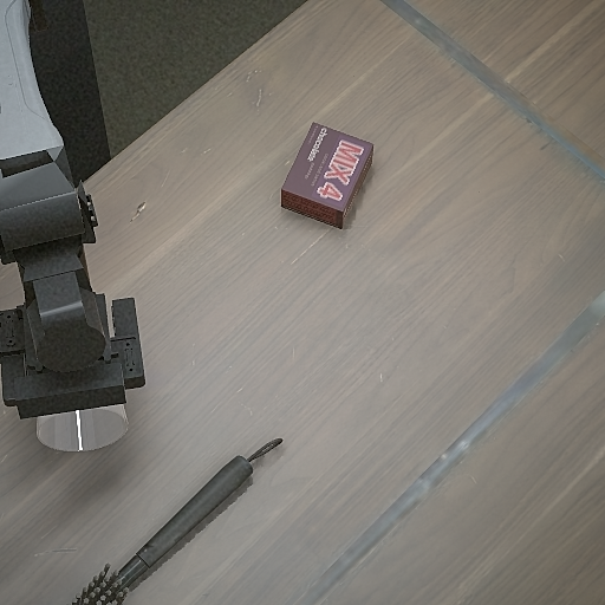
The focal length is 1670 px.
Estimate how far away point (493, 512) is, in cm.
155.8
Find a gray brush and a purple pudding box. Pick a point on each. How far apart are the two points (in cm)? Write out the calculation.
Gray brush: pixel (128, 576), depth ≈ 151.2 cm
Purple pudding box: pixel (337, 184), depth ≈ 165.8 cm
Difference across the image ≈ 41.3 cm
Depth difference = 165.8 - 151.2 = 14.6 cm
Total distance = sqrt(difference across the image^2 + depth difference^2) = sqrt(41.3^2 + 14.6^2) = 43.8 cm
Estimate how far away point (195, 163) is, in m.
1.710
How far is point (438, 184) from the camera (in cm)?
170.4
